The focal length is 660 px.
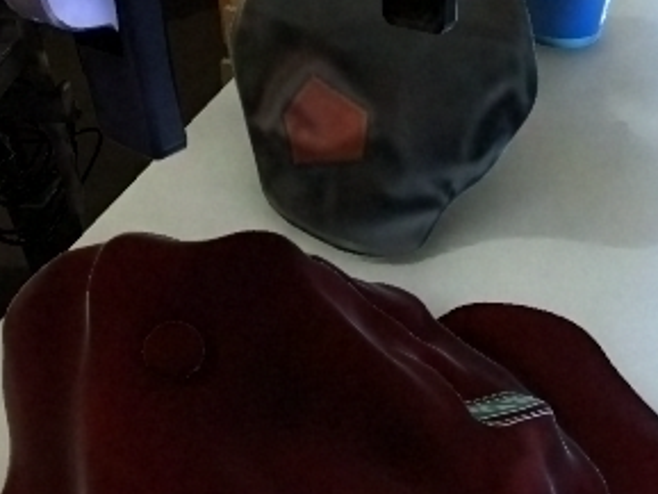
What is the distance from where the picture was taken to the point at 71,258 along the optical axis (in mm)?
203

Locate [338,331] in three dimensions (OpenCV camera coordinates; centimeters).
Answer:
(0.3, 2.3, 18.8)

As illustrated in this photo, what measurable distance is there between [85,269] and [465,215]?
22.4 cm

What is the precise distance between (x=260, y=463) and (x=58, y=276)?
0.09 m

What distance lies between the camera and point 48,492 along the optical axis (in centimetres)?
18.4

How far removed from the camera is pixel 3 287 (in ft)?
4.56

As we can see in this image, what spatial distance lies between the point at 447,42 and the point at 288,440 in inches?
8.96

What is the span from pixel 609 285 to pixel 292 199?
0.543 ft

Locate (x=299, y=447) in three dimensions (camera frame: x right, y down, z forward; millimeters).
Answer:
(-7, 48, 167)

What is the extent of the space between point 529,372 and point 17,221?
77.3 centimetres

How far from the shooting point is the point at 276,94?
1.130 feet

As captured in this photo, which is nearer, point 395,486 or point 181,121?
point 181,121

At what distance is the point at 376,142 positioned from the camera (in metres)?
0.34

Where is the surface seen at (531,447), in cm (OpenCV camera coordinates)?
(6.0, 5.8, 20.2)

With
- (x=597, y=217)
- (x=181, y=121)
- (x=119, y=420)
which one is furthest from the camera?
(x=597, y=217)

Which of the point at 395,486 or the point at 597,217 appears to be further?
the point at 597,217

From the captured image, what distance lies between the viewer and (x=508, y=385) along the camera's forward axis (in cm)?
26.0

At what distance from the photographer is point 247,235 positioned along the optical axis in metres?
0.19

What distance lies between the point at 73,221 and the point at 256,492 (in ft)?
2.88

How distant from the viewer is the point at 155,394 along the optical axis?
0.16 m

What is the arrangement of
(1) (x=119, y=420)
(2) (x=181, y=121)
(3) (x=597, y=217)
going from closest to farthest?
(2) (x=181, y=121) → (1) (x=119, y=420) → (3) (x=597, y=217)

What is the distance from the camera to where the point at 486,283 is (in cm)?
32.7
